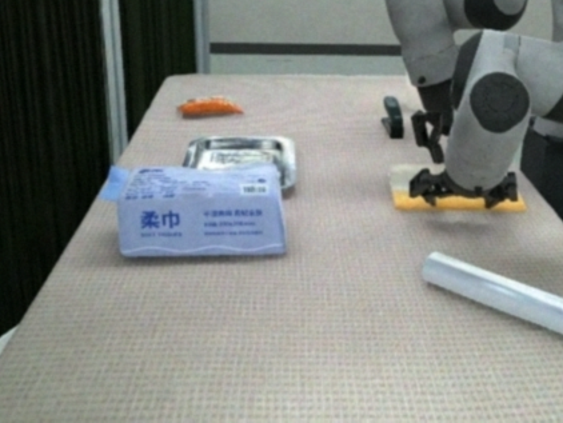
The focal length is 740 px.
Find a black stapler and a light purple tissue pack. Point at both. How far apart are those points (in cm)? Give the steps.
Black stapler: pixel (394, 132), depth ~ 145.7 cm
Light purple tissue pack: pixel (212, 199), depth ~ 96.0 cm
Gap across the image ~ 27.0 cm
Depth gap = 145.7 - 96.0 = 49.7 cm
Straight-line distance = sqrt(gap across the image**2 + depth gap**2) = sqrt(27.0**2 + 49.7**2) = 56.6 cm
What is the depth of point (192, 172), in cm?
101.8
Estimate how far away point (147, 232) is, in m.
0.96
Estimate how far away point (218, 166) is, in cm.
128.1
